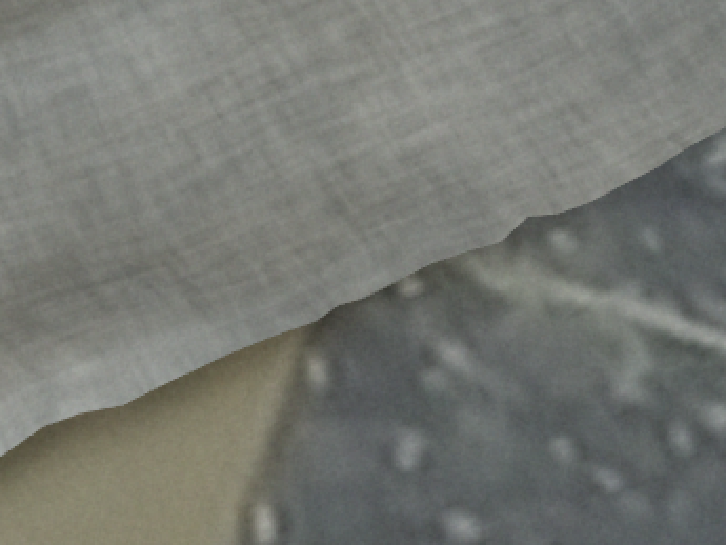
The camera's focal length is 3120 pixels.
Say the depth of the spot at (653,76).
=> 36.7 centimetres
So is the spot at (228,299) further from the camera than 20 centimetres, would you say?
=> yes
Camera-to-spot at (72,243) range?
=> 34.8 centimetres
